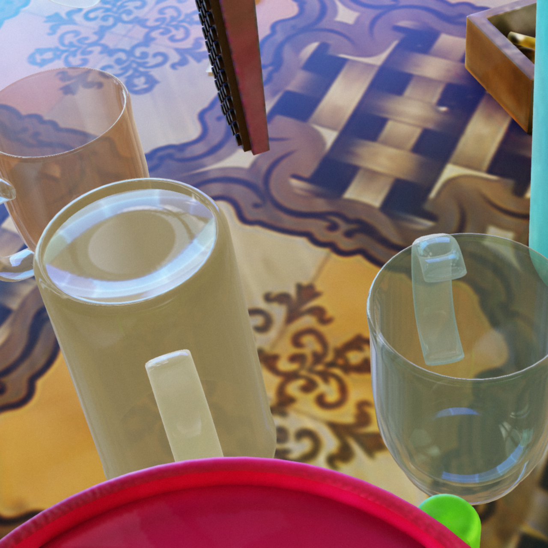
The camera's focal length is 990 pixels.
Q: Can you tell how far the translucent beige mug at column 152, row 368 is from the camera?
A: approximately 0.344 meters
Q: Can you tell how far pixel column 62, row 543 is from the camera?
A: approximately 0.202 meters
Q: Can you tell how far pixel column 171, row 465 is from the camera?
A: approximately 0.206 meters
Q: Can you tell how far pixel column 209, row 508 is from the camera?
A: approximately 0.204 meters
